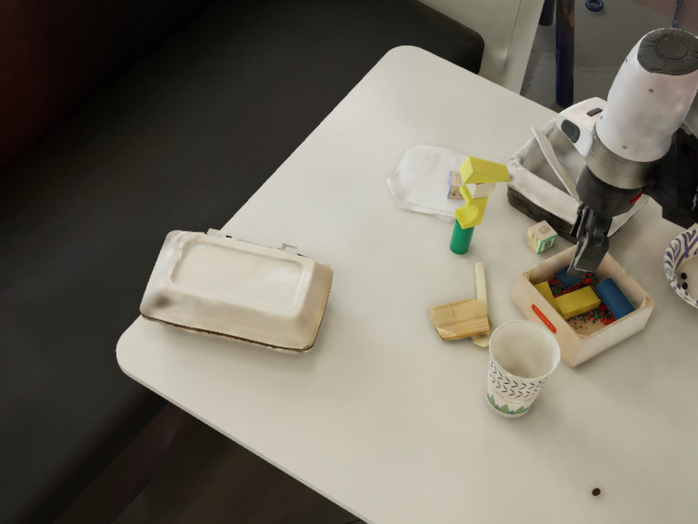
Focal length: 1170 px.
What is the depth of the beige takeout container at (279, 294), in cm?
152.9
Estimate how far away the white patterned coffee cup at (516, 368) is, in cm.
147.1
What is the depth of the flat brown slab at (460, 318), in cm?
159.5
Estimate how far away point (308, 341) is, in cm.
149.6
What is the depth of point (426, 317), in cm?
159.6
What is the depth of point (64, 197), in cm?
201.2
